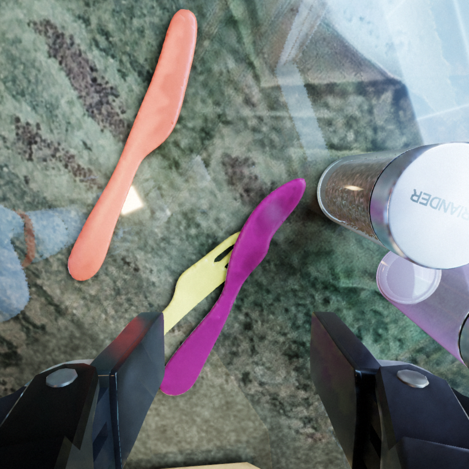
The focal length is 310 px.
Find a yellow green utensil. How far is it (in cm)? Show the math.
Position in the image: (210, 271)
Endpoints: (188, 268), (210, 292)
Apparent span = sqrt((210 - 188)**2 + (292 - 268)**2) = 33 px
True span ~ 2.2 cm
Distance = focal length * true span / apparent span = 310 * 2.2 / 33 = 20.7 cm
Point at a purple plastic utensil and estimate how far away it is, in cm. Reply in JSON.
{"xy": [280, 204], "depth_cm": 18.9}
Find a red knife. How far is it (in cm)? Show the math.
Position in the image: (172, 68)
Endpoints: (83, 280), (196, 19)
Apparent span = sqrt((196 - 83)**2 + (280 - 19)**2) = 284 px
True span ~ 17.0 cm
Distance = focal length * true span / apparent span = 310 * 17.0 / 284 = 18.6 cm
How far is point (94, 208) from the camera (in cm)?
19.2
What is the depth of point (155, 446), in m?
0.233
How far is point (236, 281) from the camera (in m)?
0.198
